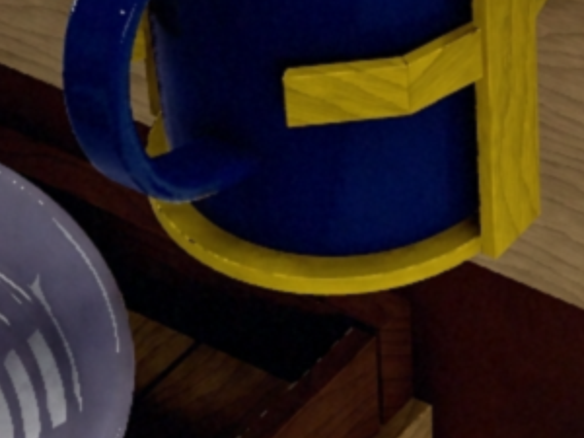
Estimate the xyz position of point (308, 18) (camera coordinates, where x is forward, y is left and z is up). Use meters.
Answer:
(0.616, -0.003, 0.034)

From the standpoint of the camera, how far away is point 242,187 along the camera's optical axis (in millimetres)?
649

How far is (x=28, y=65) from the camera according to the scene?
0.818m

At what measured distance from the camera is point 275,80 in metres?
0.627

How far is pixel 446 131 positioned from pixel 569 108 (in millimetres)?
82

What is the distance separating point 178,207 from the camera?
669 mm

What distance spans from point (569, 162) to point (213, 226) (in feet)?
0.313

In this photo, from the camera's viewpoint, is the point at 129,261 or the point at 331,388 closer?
the point at 331,388

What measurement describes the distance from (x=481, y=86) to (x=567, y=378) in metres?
0.146

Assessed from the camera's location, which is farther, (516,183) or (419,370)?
(419,370)

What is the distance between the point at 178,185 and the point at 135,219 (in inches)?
7.35

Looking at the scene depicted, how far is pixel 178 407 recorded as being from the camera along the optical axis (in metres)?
0.799

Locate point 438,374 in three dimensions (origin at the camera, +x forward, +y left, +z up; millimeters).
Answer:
(790, -32, -34)

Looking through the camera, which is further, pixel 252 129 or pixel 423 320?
pixel 423 320

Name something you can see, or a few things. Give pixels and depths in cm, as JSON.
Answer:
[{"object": "holder", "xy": [507, 131], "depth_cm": 64.3}]

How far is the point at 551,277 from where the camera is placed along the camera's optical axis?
2.460 ft

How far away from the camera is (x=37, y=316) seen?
0.801m

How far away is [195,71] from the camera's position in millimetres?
637
